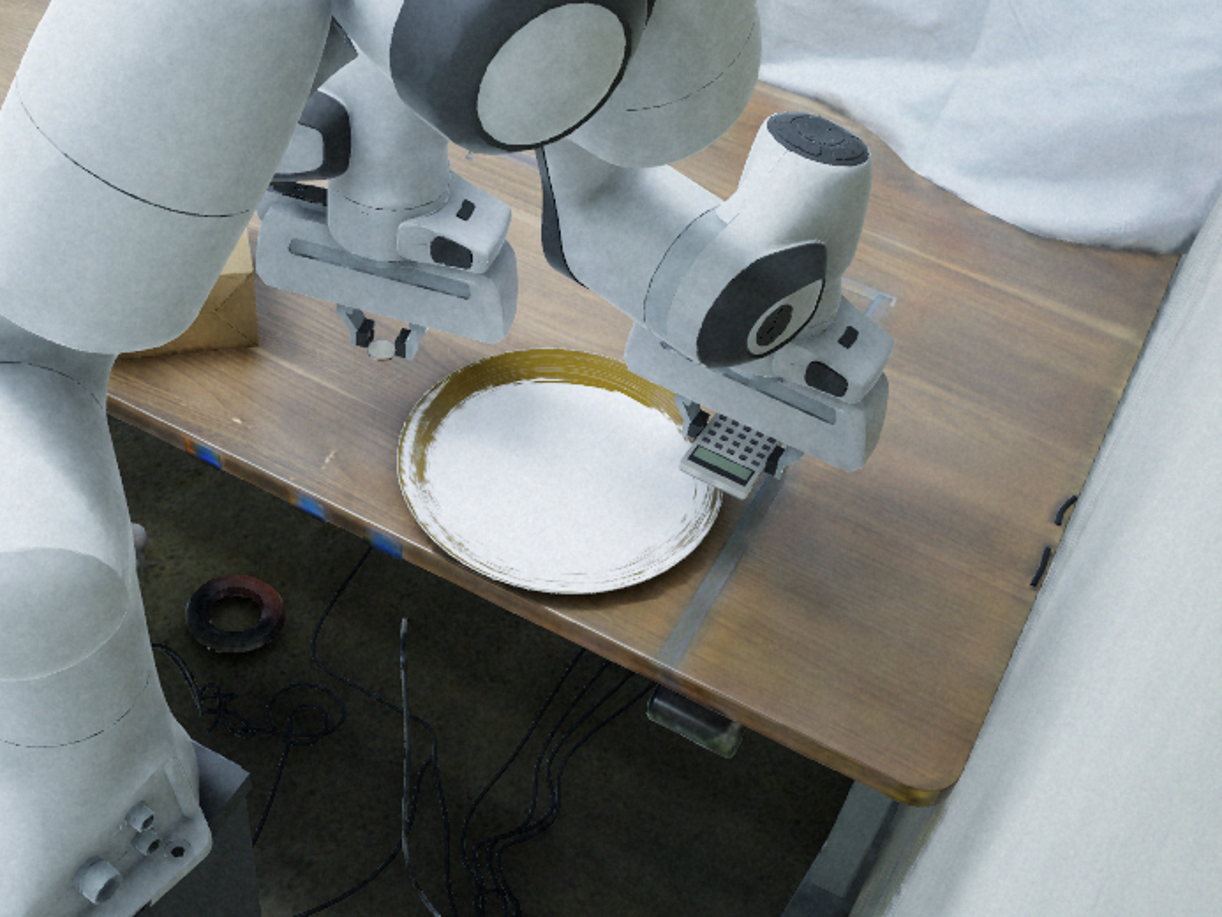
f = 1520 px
Input: Does the dark ring near (263, 632) surpass 1 ft in width? (Y/N)
Output: N
Input: Could you estimate how far the dark ring near (263, 632) is from the camera? Measure in feet. Just the number.
Output: 6.9
